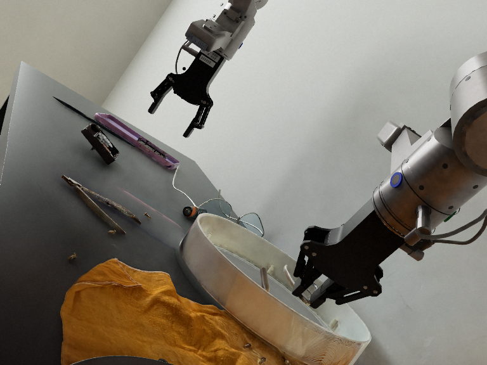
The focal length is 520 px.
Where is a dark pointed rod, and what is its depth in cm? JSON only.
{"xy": [95, 121], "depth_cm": 83.4}
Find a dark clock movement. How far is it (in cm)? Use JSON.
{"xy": [103, 150], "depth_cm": 65.7}
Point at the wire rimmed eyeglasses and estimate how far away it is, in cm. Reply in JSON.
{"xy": [252, 224], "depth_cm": 73.3}
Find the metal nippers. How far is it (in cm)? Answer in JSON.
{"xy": [92, 204], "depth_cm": 49.2}
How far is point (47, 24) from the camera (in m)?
1.991
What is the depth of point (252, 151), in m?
0.999
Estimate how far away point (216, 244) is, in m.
0.633
